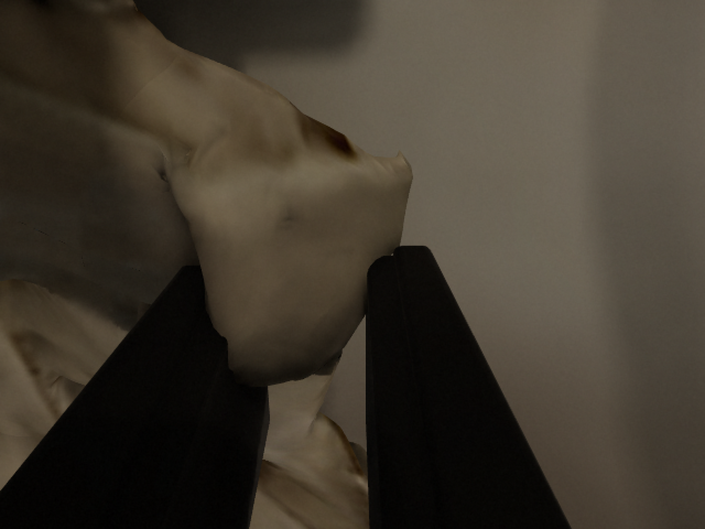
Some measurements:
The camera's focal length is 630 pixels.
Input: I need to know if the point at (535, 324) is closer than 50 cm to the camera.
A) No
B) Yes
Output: B
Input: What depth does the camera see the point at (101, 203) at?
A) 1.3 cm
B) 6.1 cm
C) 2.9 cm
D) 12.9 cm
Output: B
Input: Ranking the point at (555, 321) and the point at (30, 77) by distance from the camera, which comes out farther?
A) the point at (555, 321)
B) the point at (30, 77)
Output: A
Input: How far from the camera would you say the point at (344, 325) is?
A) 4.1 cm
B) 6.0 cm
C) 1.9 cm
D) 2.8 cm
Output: B
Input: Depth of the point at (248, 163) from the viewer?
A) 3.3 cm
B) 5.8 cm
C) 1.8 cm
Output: B
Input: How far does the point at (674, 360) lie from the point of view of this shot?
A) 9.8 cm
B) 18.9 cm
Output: B
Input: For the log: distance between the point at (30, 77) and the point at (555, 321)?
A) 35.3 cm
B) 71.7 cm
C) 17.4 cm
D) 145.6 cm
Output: C
